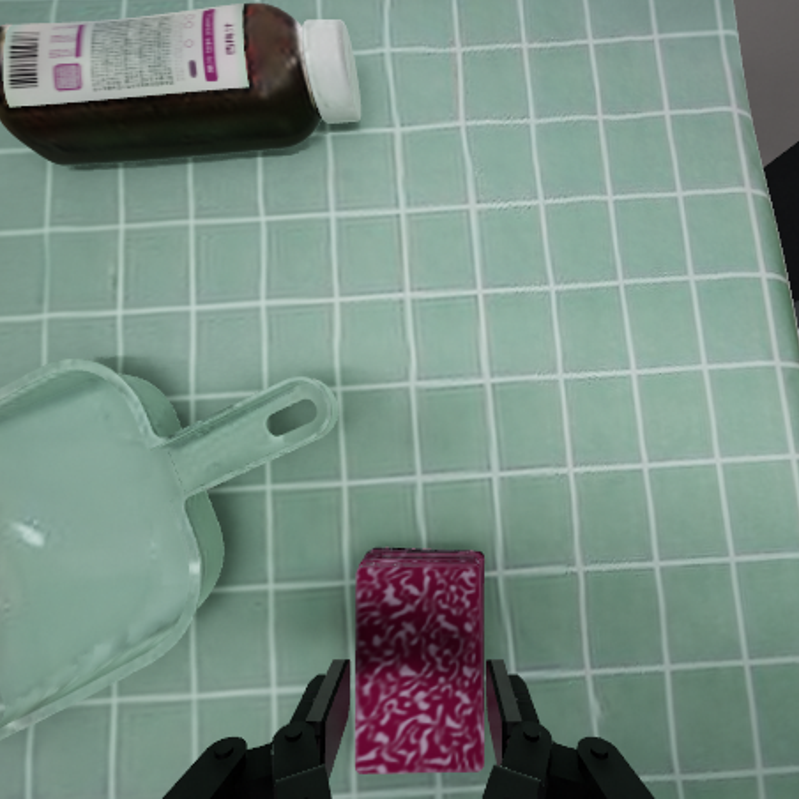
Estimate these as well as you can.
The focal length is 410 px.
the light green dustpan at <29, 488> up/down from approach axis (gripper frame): 7.2 cm up
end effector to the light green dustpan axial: 3.2 cm
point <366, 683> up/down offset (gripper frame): 1.0 cm down
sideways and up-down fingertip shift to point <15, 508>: 20.1 cm to the left and 6.3 cm up
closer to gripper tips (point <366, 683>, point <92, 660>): point <366, 683>
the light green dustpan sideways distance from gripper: 19.5 cm to the left
